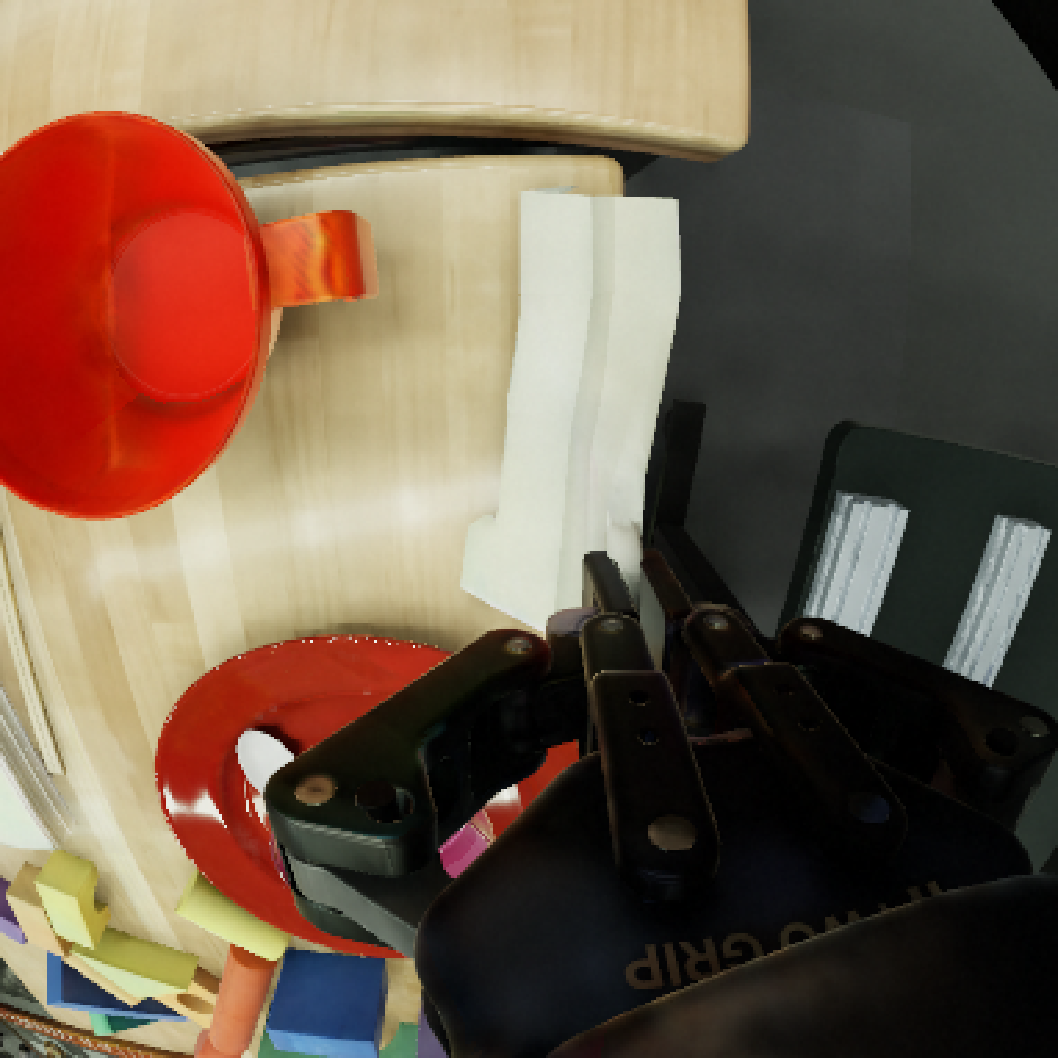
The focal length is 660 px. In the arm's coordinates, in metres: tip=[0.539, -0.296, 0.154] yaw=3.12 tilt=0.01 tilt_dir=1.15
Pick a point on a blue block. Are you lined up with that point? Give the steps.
Blue block: at (314, 981)
Spot straight below the gripper: (567, 463)
Gap right in the image ≈ -0.163 m
Gap up in the image ≈ -0.363 m
Image right, in the arm's axes = (cos(yaw), sin(yaw)) = (cos(3.12), sin(3.12)) = (-1.000, 0.022)
Image up, in the arm's axes = (-sin(yaw), cos(yaw)) = (-0.022, -1.000)
Move = gap right × image right + gap up × image up = -0.163 × (-1.000, 0.022) + (-0.363) × (-0.022, -1.000) = (0.171, 0.359) m
Goal = tip + move = (0.539, -0.296) + (0.171, 0.359) = (0.710, 0.063) m
Length of the move = √(0.171² + 0.359²) = 0.398 m
Lined up (within 0.02 m)? 0.398 ≥ 0.02, so no
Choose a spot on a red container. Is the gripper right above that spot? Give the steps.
Red container: at (159, 272)
Spot straight below the gripper: (567, 463)
Gap right in the image ≈ -0.172 m
Gap up in the image ≈ 0.091 m
Image right, in the arm's axes = (cos(yaw), sin(yaw)) = (cos(3.12), sin(3.12)) = (-1.000, 0.022)
Image up, in the arm's axes = (-sin(yaw), cos(yaw)) = (-0.022, -1.000)
Move = gap right × image right + gap up × image up = -0.172 × (-1.000, 0.022) + 0.091 × (-0.022, -1.000) = (0.170, -0.095) m
Goal = tip + move = (0.539, -0.296) + (0.170, -0.095) = (0.709, -0.391) m
Length of the move = √(0.170² + (-0.095)²) = 0.195 m
Lined up (within 0.02 m)? 0.195 ≥ 0.02, so no
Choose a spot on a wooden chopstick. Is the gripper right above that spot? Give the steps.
Wooden chopstick: at (9, 596)
Spot straight below the gripper: (567, 463)
Gap right in the image ≈ -0.298 m
Gap up in the image ≈ -0.062 m
Image right, in the arm's axes = (cos(yaw), sin(yaw)) = (cos(3.12), sin(3.12)) = (-1.000, 0.022)
Image up, in the arm's axes = (-sin(yaw), cos(yaw)) = (-0.022, -1.000)
Move = gap right × image right + gap up × image up = -0.298 × (-1.000, 0.022) + (-0.062) × (-0.022, -1.000) = (0.299, 0.055) m
Goal = tip + move = (0.539, -0.296) + (0.299, 0.055) = (0.838, -0.241) m
Length of the move = √(0.299² + 0.055²) = 0.304 m
Lined up (within 0.02 m)? 0.304 ≥ 0.02, so no
